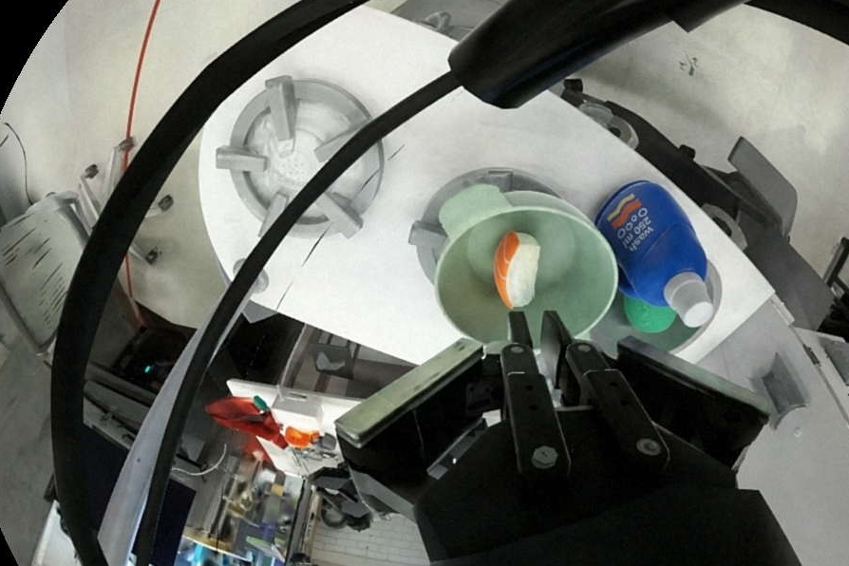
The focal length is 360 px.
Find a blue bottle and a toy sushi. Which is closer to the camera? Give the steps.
Blue bottle: pixel (658, 245), depth ≈ 19.5 cm
Toy sushi: pixel (522, 251), depth ≈ 23.0 cm
Comparison: 19.5 < 23.0
Closer to the camera: blue bottle
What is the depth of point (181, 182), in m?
1.065
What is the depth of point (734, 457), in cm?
8.2
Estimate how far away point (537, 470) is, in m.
0.071
